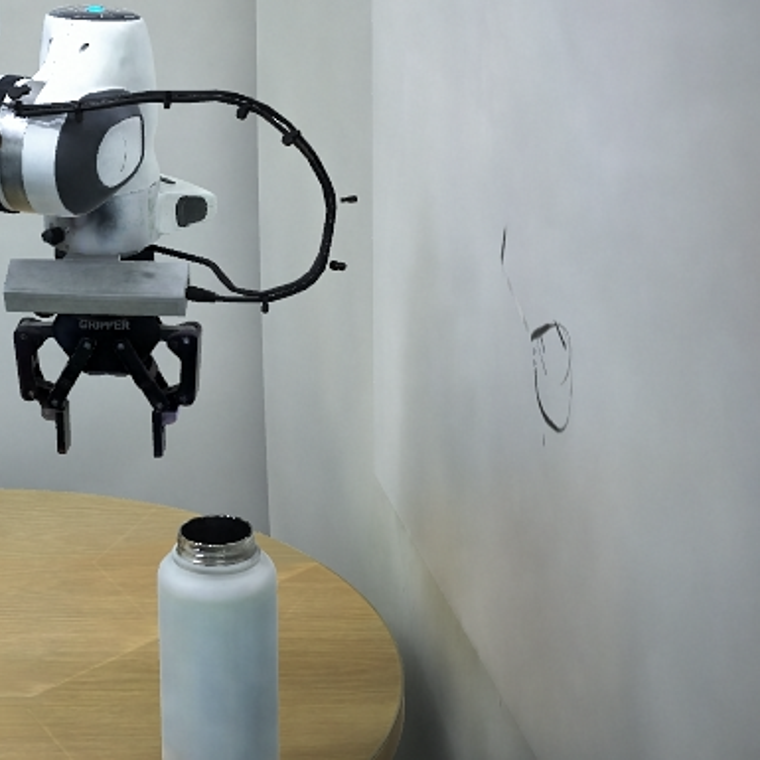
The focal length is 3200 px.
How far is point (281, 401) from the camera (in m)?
3.291
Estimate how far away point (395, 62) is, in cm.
253.9
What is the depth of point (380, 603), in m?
2.904
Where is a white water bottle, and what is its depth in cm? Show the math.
Pixel: (218, 553)
Endpoints: (160, 637), (278, 637)
Size in the image = 278 − 160 = 118 px
Real size ≈ 8.9 cm
Distance = focal length × real size / size in the image = 3200 × 8.9 / 118 = 241.4 cm
